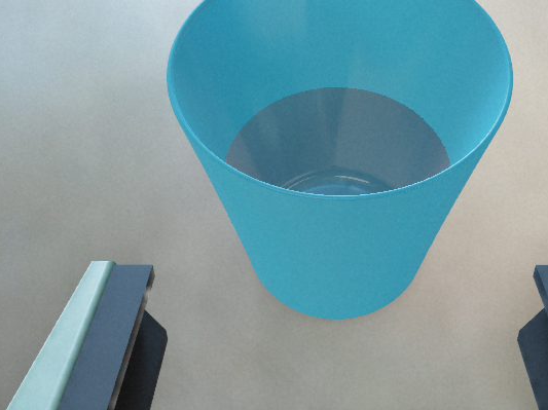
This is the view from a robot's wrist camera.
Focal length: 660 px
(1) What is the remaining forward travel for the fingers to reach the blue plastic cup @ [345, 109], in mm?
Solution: 67
